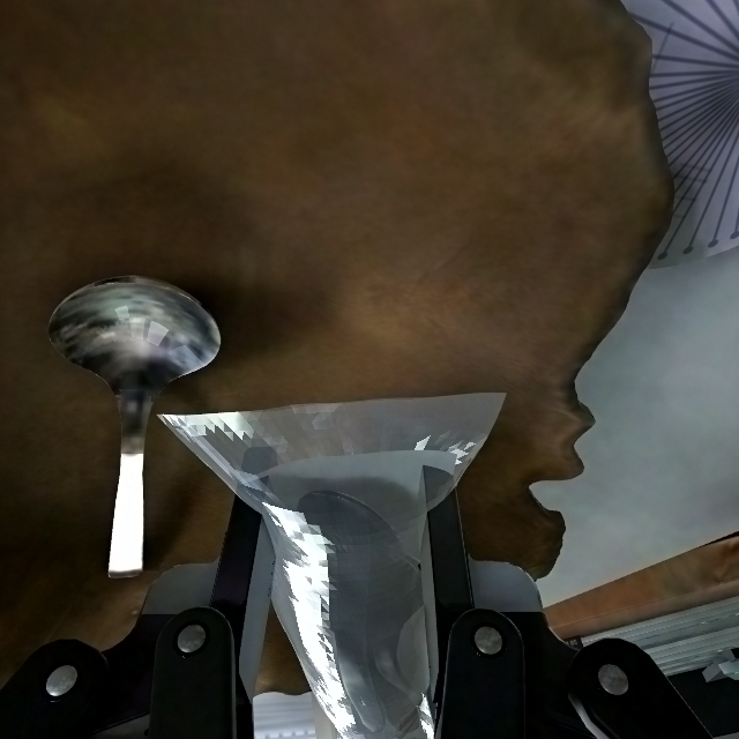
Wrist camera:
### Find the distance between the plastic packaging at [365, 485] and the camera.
10.0 centimeters

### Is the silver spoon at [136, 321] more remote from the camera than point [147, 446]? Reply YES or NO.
NO

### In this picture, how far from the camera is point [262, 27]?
6.2 centimeters

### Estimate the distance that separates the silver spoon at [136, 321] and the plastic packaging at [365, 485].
6.3 centimeters

